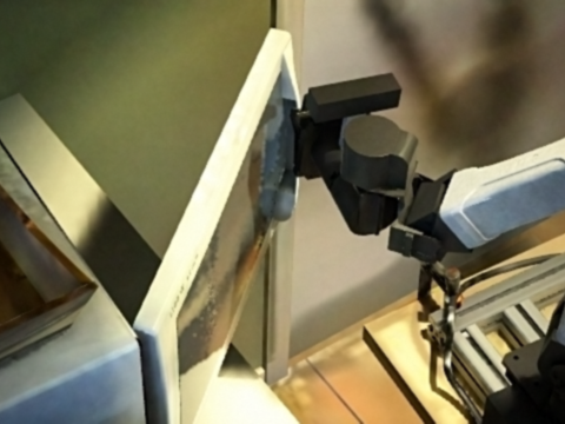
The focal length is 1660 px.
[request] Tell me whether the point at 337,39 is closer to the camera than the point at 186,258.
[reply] nope
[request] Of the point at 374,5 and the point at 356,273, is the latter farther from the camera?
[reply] yep
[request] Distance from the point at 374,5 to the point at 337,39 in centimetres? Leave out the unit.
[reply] 8
